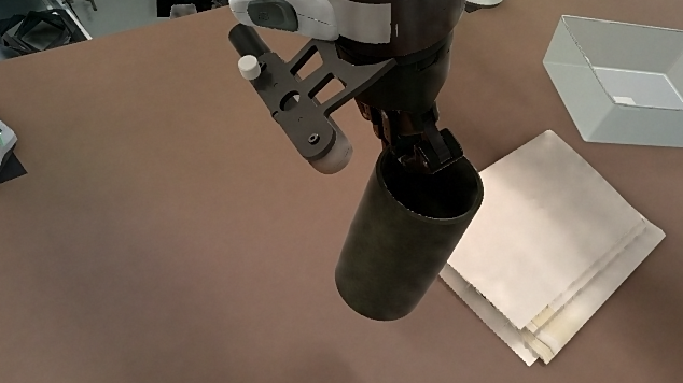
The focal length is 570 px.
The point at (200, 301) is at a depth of 25.6 inches.
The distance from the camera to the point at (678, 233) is 35.2 inches.
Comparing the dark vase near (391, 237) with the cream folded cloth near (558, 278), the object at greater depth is the cream folded cloth.
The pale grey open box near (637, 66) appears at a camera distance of 46.1 inches.
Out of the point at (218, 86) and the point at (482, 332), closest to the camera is the point at (482, 332).
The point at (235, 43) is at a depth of 14.2 inches.
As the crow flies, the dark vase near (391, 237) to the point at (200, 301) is 11.6 inches.
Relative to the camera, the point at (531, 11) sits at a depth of 49.8 inches.
